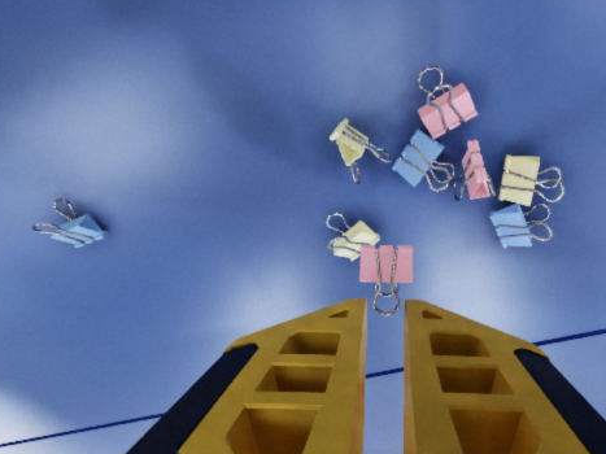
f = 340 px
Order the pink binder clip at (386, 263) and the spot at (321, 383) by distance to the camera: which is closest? the spot at (321, 383)
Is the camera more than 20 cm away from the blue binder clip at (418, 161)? no
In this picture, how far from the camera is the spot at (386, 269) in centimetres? about 8.9 cm
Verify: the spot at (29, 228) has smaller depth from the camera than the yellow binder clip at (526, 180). no
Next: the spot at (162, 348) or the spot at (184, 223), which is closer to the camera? the spot at (184, 223)
